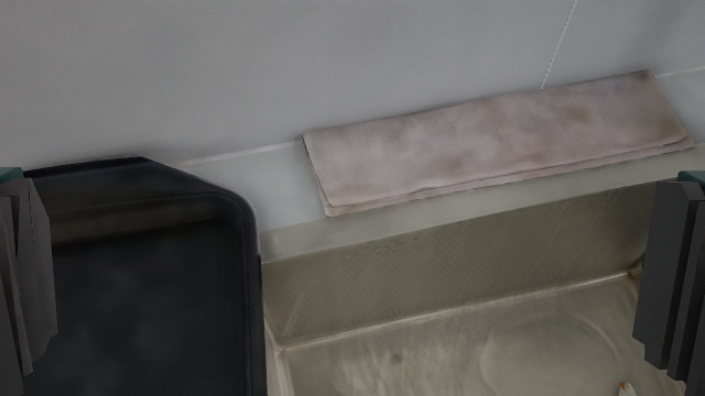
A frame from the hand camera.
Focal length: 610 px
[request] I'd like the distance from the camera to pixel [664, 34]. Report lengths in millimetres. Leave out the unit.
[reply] 441
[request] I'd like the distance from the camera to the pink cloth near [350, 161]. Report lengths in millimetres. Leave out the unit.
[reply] 439
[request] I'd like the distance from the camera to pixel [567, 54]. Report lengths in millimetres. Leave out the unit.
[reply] 436
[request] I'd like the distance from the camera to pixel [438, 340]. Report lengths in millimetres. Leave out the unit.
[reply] 558
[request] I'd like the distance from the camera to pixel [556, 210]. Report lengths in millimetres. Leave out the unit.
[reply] 444
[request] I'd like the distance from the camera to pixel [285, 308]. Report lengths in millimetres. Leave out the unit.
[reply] 485
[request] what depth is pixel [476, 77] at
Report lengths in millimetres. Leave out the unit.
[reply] 436
